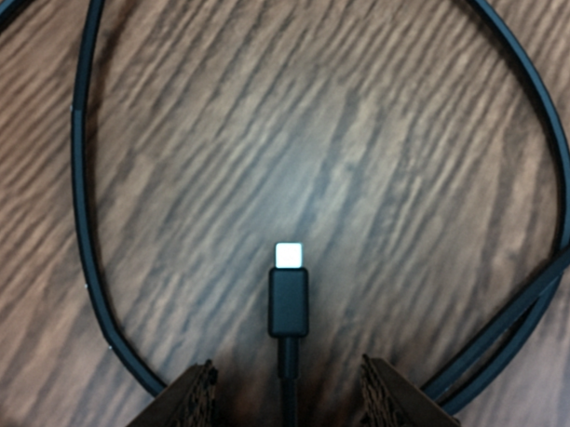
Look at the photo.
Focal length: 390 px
Tell which is farther away: the small usb plug near <288, 294> or the surface at <183, 78>. Return JSON.

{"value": "surface at <183, 78>"}

Tell which is farther away: the surface at <183, 13> or the black charging cable near <528, 299>. Return JSON.

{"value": "surface at <183, 13>"}

Tell which is farther away: the surface at <81, 271> or the surface at <543, 33>. Return JSON.

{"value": "surface at <543, 33>"}

How far apart are the small usb plug near <288, 294> and the black charging cable near <528, 299> in real space, point to point? I need it in centimetres. Return JSON.

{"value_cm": 6.2}

The surface at <171, 6> is how far from the camera? I need it in centimetres. Return JSON.

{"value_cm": 13.7}

Please report the distance between the lens and the surface at <129, 189>. I need it in centimetres. Return JSON.

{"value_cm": 11.9}

How far off is the surface at <464, 180> from whoever took this picture? I need it in centimetres. Return JSON.

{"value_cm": 12.0}

